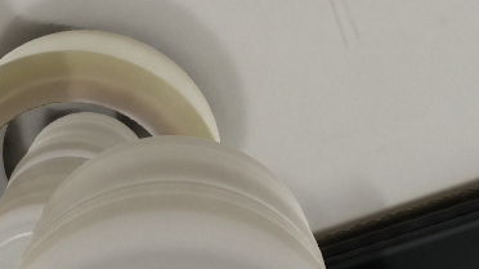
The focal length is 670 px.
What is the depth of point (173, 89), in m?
0.237
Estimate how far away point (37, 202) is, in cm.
19.7
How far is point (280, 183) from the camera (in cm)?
11.8
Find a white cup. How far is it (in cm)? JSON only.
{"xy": [67, 162], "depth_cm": 22.8}
